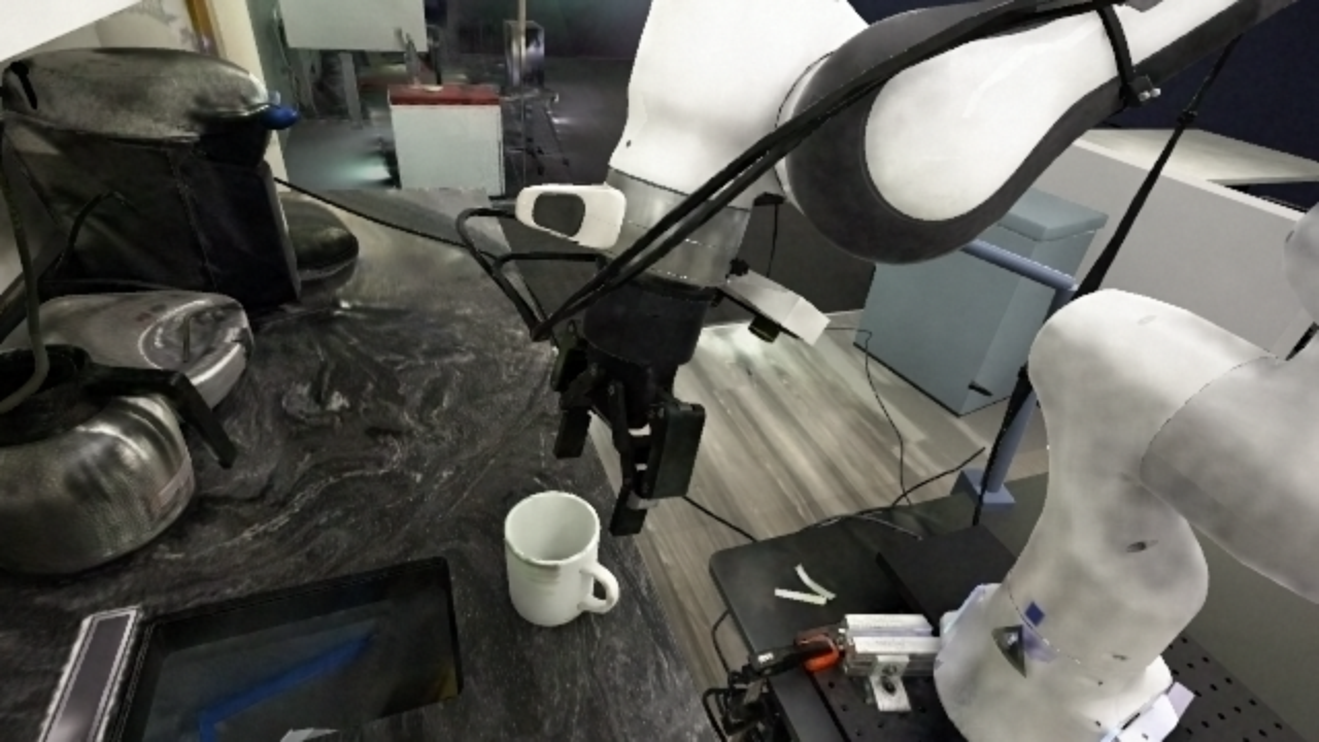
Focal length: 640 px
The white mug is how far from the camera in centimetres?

59 cm

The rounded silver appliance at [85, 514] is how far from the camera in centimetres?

53 cm

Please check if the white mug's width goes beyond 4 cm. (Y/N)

Y

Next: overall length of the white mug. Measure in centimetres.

11 cm

